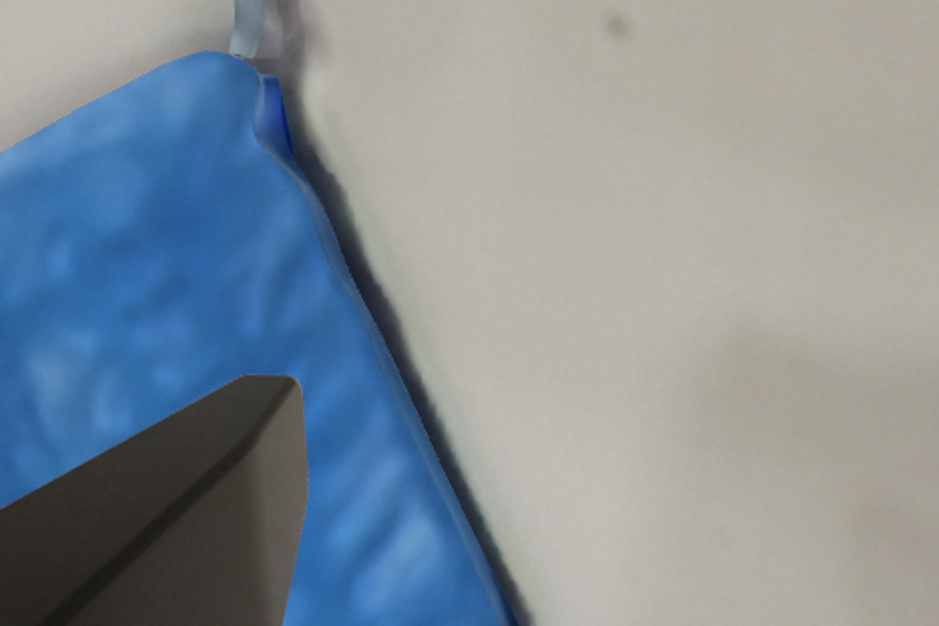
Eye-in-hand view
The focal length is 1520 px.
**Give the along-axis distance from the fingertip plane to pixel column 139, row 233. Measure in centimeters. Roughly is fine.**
Around 8 centimeters

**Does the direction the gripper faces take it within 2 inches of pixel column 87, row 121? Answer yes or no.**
No

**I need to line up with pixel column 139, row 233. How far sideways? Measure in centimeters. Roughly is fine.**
Left by 7 centimeters

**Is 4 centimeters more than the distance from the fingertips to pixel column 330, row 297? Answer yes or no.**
No

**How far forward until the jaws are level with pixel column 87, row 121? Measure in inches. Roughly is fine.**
Around 4 inches

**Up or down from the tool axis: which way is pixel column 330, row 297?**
Down

